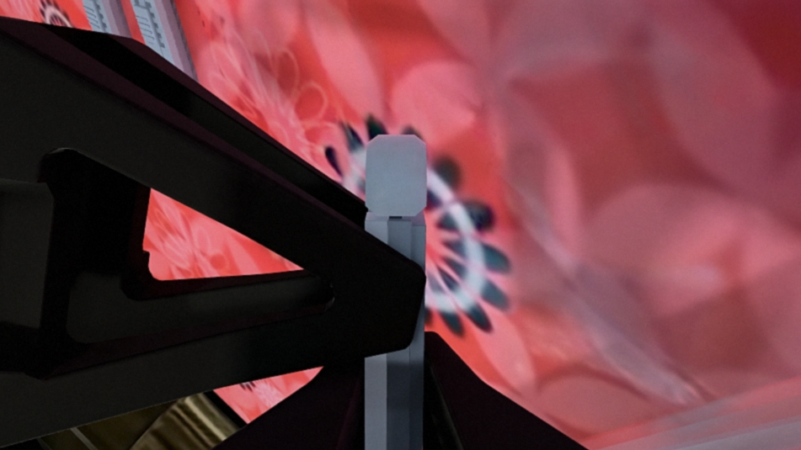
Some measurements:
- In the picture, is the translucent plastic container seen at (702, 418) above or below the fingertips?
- below
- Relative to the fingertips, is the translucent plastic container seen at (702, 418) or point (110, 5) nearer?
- the translucent plastic container seen at (702, 418)
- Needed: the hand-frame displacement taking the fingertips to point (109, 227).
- left by 6 cm, then up by 3 cm, then forward by 1 cm
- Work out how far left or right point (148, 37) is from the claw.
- left by 11 cm
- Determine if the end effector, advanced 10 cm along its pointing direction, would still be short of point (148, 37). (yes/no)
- yes
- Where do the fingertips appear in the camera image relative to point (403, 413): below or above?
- above
